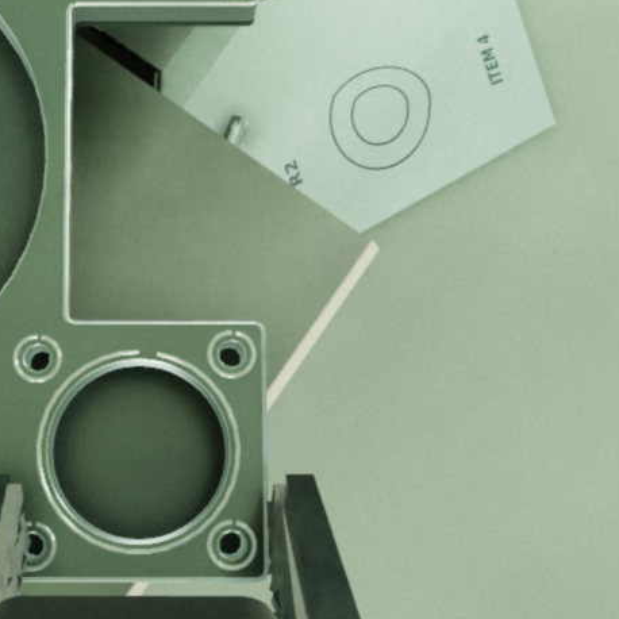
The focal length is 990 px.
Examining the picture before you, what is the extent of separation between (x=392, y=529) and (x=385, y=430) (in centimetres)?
4.5

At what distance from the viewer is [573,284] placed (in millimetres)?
485

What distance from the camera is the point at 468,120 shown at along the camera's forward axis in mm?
483

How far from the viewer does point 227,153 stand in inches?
8.50

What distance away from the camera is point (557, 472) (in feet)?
1.552

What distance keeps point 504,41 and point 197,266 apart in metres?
0.323

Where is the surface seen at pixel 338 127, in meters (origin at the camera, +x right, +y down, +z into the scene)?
(0.012, -0.084, 0.472)

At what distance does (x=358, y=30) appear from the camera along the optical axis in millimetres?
480

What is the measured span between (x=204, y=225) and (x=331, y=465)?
0.261 m

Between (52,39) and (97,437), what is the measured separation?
6.8 cm

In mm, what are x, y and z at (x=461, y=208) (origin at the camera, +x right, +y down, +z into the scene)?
(70, -47, 481)

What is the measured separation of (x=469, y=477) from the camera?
0.466 metres

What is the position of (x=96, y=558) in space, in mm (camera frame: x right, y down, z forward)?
(-34, 40, 152)

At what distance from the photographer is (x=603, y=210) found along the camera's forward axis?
49.2cm

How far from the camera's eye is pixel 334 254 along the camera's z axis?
0.217 metres

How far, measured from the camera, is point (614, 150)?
49.6 cm
